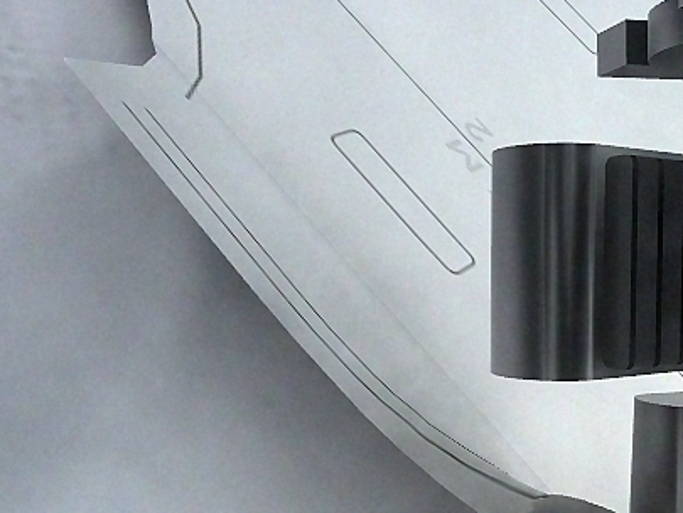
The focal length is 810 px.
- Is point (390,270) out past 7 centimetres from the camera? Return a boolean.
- True
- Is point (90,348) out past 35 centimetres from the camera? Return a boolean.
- False
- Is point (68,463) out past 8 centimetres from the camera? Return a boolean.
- True
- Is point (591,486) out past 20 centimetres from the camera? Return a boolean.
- False
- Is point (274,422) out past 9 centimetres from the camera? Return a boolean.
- True
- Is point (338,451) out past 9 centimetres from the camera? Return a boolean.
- True
